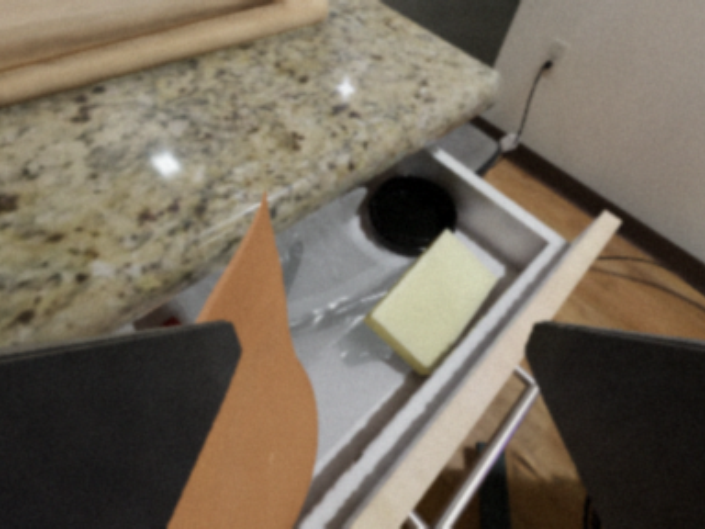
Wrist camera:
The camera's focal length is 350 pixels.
**which is deeper the spot at (144, 210) or the yellow sponge @ (436, 283)**
the yellow sponge @ (436, 283)

**Please give distance of the spot at (325, 177) from the wooden cutting board @ (221, 32).**
~6.4 inches

**Work out how far the spot at (325, 177) is from the camera's viewpoint.**
~9.5 inches

**How far is the wooden cutting board @ (221, 32) from me, looking through this camera?**
~11.6 inches

**does the black bowl @ (395, 223) exceed 30 inches in distance from the camera**
no

**Next: the spot at (472, 166) or the spot at (632, 56), which is closer to the camera?**
the spot at (472, 166)

